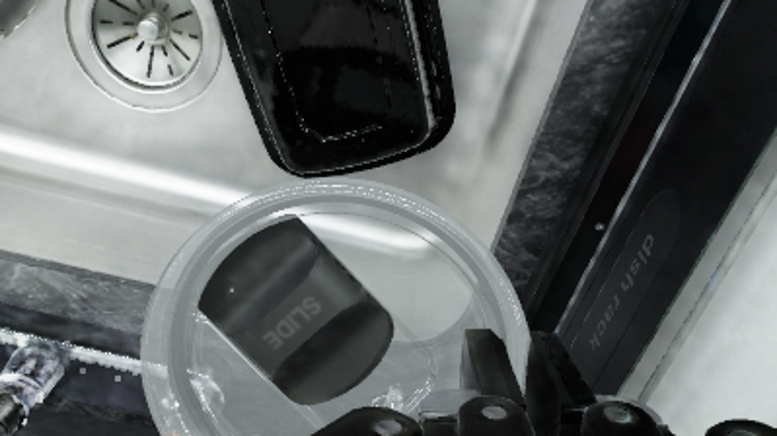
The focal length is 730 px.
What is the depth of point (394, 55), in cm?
48.8
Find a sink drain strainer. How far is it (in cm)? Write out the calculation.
Location: (150, 45)
Edges: (93, 28), (202, 28)
Size in the image = 202 − 93 = 109 px
True size ≈ 8.1 cm
Depth = focal length × true size / size in the image = 730 × 8.1 / 109 = 54.2 cm
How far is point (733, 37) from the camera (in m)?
0.301
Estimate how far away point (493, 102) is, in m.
0.544
